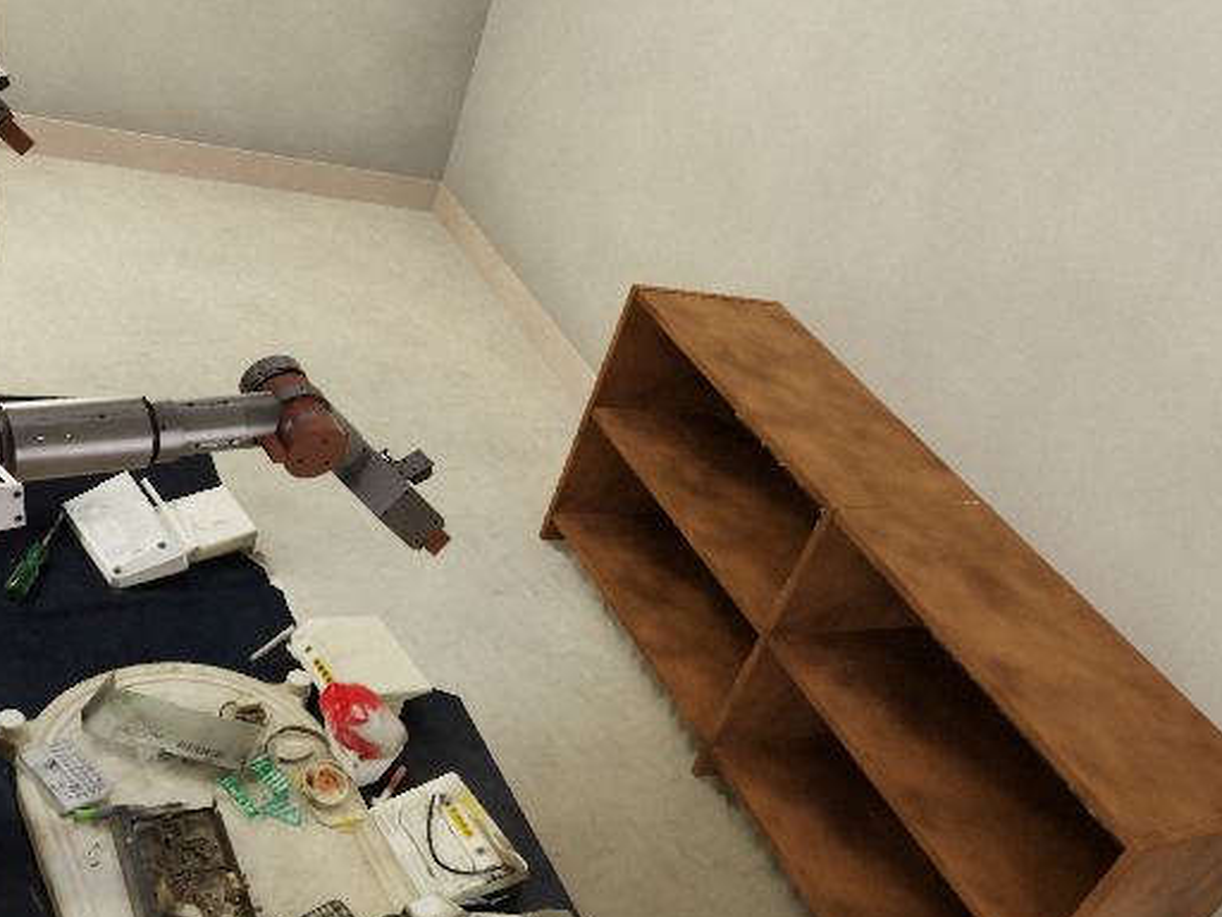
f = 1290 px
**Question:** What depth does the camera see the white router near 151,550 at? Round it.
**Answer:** 228 cm

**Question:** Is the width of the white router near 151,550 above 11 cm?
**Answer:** yes

